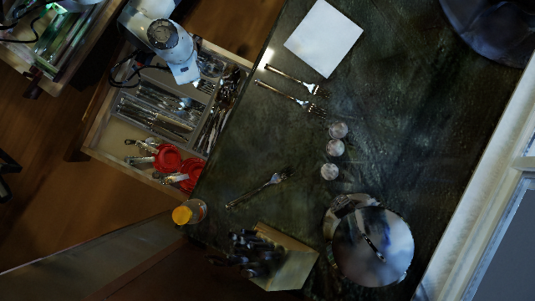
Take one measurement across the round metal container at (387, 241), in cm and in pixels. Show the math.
Real size: about 16.5 cm
Edges: (347, 213), (397, 279)
Size in pixels = sqrt((397 - 347)^2 + (279 - 213)^2) = 83 px
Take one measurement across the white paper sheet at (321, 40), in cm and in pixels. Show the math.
Real size: about 15.7 cm
Edges: (305, 62), (341, 14)
Size in pixels = sqrt((341 - 305)^2 + (62 - 14)^2) = 60 px
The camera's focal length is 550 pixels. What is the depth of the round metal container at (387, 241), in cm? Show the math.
Depth = focal length * real size / size in pixels = 550 * 16.5 / 83 = 109.3 cm
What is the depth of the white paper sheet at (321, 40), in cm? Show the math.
Depth = focal length * real size / size in pixels = 550 * 15.7 / 60 = 143.9 cm
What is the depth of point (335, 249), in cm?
111.0
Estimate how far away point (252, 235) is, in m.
1.247
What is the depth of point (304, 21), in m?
1.452
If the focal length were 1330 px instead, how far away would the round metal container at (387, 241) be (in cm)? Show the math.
Depth = focal length * real size / size in pixels = 1330 * 16.5 / 83 = 264.4 cm
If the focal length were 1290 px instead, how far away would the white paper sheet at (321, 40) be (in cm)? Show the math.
Depth = focal length * real size / size in pixels = 1290 * 15.7 / 60 = 337.6 cm
